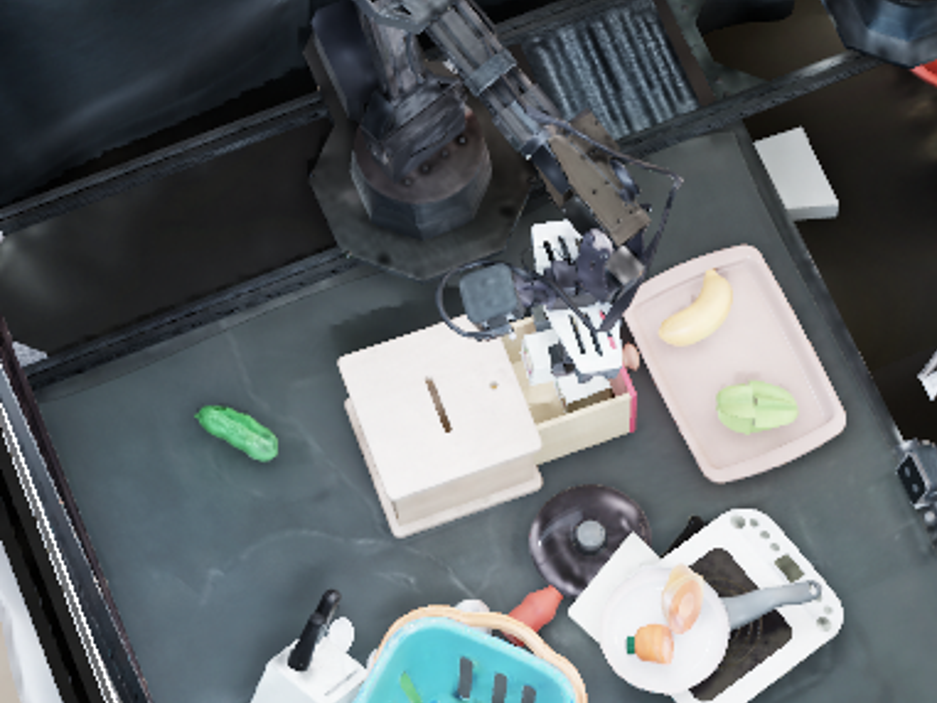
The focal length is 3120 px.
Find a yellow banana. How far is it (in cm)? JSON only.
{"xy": [694, 315], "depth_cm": 297.0}
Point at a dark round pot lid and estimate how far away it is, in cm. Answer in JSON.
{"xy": [586, 510], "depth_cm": 291.6}
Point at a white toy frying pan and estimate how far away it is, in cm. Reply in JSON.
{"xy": [616, 625], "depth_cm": 284.7}
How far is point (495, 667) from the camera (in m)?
2.77
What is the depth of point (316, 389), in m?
2.98
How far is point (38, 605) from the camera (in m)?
1.53
